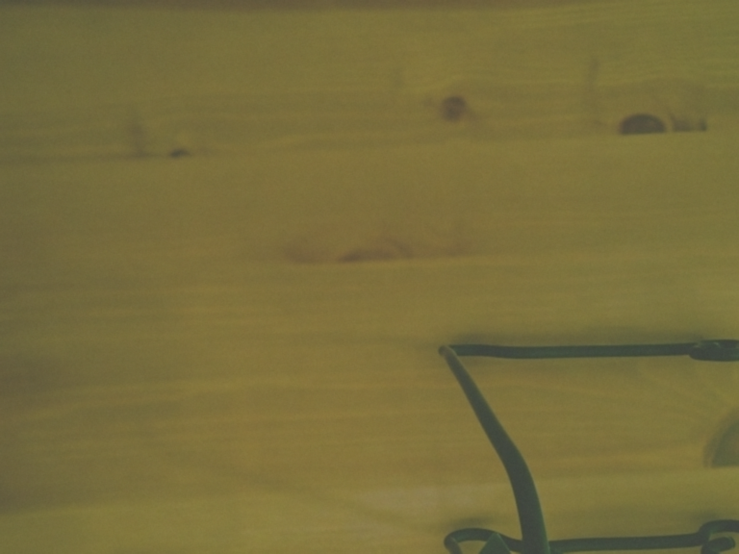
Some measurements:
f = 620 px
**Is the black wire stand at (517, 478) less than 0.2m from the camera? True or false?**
True

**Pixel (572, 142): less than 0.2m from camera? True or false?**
False

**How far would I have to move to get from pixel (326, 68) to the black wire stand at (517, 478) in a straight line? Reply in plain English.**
Around 0.189m.

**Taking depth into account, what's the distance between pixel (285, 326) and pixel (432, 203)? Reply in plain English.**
That's roughly 0.079m.

